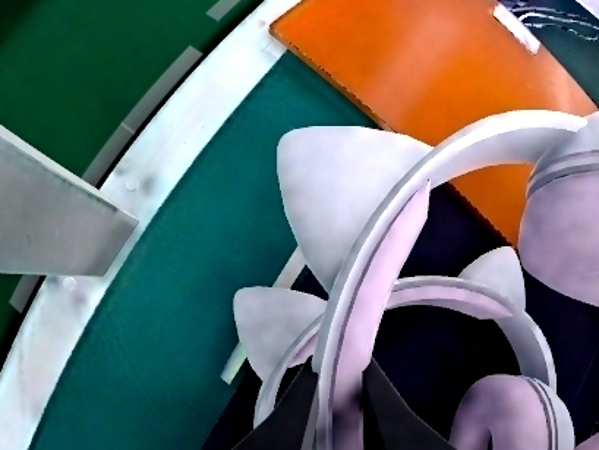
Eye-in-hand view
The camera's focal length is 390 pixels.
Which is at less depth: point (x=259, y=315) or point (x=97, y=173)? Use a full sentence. Of point (x=259, y=315) and point (x=97, y=173), nearest the camera position is point (x=259, y=315).
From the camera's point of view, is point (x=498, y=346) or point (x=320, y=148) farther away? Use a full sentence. Of the two, point (x=320, y=148) and point (x=498, y=346), the farther is point (x=498, y=346).
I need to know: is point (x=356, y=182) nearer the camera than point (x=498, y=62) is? yes
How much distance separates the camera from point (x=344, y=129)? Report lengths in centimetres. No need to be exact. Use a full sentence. Seen from the camera, point (x=344, y=129) lies at a depth of 12 cm.
